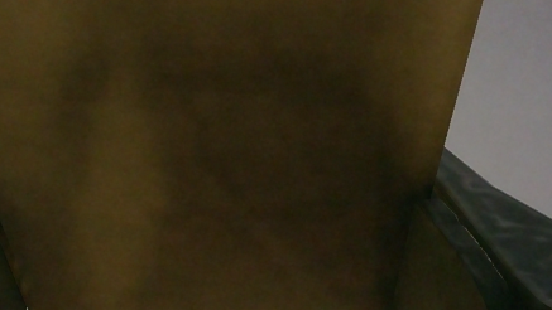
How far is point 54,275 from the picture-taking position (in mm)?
129

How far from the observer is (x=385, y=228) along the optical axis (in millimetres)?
117

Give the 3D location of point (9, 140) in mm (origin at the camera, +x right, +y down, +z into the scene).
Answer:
(-28, -2, 105)

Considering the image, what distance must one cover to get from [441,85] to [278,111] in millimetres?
16

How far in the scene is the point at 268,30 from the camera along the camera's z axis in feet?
0.296

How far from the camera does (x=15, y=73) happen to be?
0.096 metres

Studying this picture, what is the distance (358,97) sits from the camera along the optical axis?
0.098m

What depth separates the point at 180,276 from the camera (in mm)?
128

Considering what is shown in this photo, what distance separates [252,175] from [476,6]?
0.108 feet

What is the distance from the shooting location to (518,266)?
91 millimetres

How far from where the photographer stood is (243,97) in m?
0.098

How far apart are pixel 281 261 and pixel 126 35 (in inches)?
1.69

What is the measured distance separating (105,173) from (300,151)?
22mm

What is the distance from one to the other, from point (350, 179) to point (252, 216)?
0.044 feet

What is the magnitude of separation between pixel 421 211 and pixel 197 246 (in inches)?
1.12

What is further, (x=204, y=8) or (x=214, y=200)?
(x=214, y=200)

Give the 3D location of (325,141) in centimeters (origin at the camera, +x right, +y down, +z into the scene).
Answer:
(0.5, -0.1, 10.3)

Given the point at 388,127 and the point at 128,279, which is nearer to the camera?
the point at 388,127

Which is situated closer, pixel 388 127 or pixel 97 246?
pixel 388 127

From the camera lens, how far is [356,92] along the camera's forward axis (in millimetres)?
97

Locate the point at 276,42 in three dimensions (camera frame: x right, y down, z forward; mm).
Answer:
(0, -10, 91)
